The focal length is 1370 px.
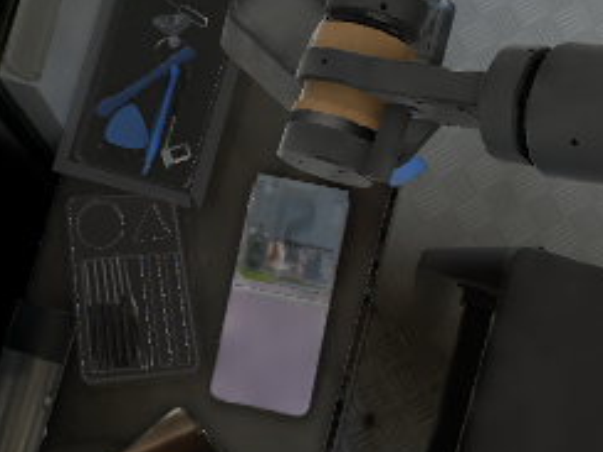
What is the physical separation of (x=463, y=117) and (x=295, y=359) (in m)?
0.392

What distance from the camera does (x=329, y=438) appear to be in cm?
103.9

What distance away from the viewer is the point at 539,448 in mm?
1289

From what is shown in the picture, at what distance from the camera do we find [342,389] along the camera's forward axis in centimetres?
103.6

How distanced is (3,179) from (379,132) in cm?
46.8

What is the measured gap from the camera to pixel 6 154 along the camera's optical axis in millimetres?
1036

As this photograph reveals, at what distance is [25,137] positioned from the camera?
1.090 m

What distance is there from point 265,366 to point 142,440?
0.103 m

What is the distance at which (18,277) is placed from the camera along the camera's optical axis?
3.975 ft

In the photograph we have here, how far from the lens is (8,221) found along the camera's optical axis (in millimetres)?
1108

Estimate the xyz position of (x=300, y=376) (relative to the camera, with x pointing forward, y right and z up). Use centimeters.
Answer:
(99.7, -0.1, -10.9)

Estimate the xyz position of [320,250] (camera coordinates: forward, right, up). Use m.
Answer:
(1.008, 0.014, -0.018)

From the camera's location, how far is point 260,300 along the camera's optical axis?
1.004 metres
